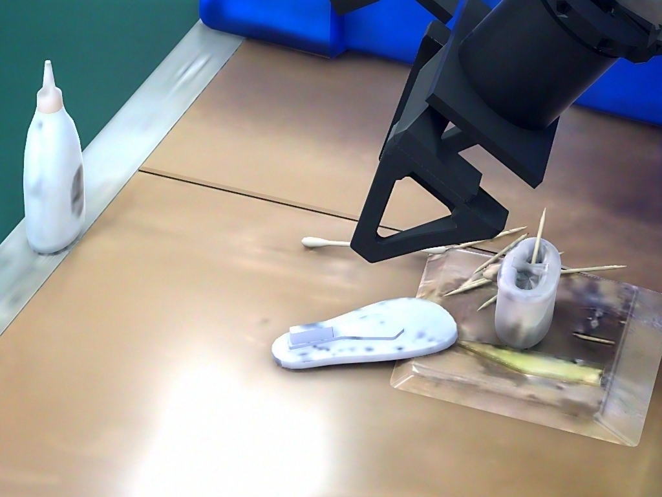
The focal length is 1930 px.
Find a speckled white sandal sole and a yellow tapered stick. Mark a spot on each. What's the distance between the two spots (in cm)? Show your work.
Speckled white sandal sole: pixel (377, 332), depth ≈ 101.0 cm
Yellow tapered stick: pixel (564, 368), depth ≈ 99.5 cm
Difference across the image ≈ 9.7 cm
Depth difference = 101.0 - 99.5 = 1.5 cm
Straight-line distance = √(difference across the image² + depth difference²) = √(9.7² + 1.5²) = 9.8 cm
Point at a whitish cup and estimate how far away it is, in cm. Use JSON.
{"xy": [526, 281], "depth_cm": 101.1}
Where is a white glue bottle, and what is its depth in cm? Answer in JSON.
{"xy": [65, 187], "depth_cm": 105.7}
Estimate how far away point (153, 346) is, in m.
1.015
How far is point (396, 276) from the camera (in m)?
1.073
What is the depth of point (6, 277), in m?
1.057
